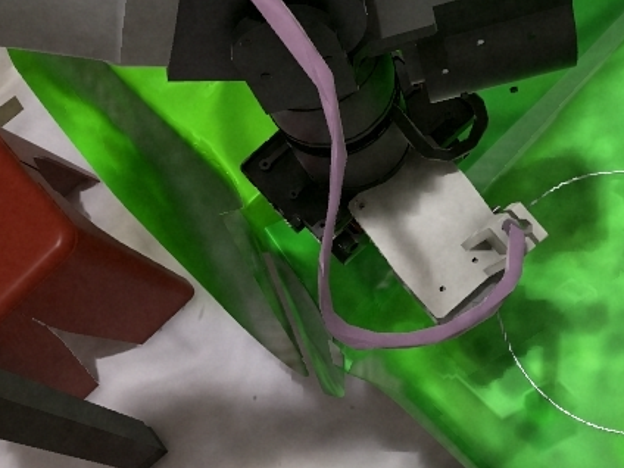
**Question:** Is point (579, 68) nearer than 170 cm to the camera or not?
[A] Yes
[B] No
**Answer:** A

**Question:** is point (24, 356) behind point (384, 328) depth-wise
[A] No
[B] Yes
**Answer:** B

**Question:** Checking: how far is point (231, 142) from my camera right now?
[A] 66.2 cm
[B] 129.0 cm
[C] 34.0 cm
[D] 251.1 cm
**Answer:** A

